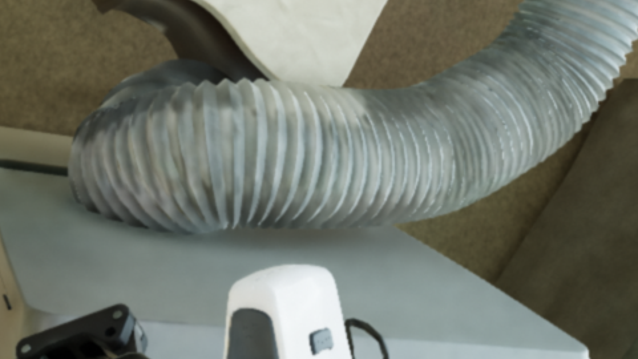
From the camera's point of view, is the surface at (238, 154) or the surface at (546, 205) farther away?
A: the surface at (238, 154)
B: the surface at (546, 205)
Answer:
B
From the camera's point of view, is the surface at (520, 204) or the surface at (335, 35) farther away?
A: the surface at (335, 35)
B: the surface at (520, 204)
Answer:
B
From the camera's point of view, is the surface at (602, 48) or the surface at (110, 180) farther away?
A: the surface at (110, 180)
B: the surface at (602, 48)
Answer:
B
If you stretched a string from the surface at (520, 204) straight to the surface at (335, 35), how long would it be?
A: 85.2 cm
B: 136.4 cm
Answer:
A
